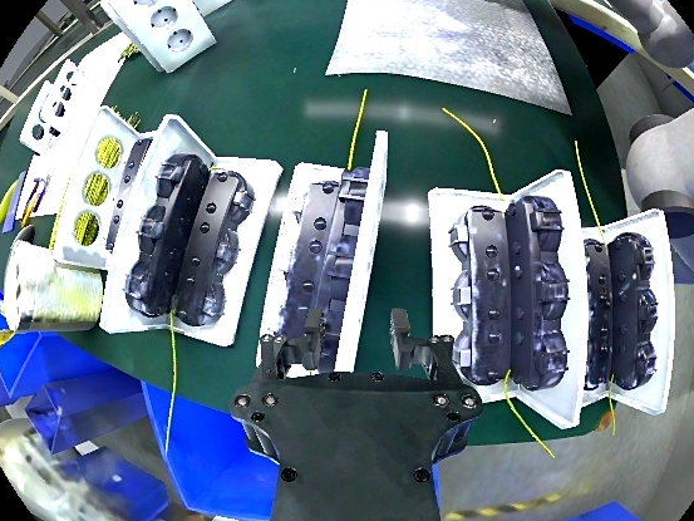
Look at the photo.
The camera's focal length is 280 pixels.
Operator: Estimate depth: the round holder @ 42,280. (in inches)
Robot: 6.6
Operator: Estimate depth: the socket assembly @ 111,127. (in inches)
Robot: 9.2
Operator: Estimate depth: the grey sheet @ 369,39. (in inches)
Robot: 10.7
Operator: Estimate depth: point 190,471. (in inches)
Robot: 15.8
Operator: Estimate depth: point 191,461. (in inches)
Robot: 16.5
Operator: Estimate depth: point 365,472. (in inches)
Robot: 2.5
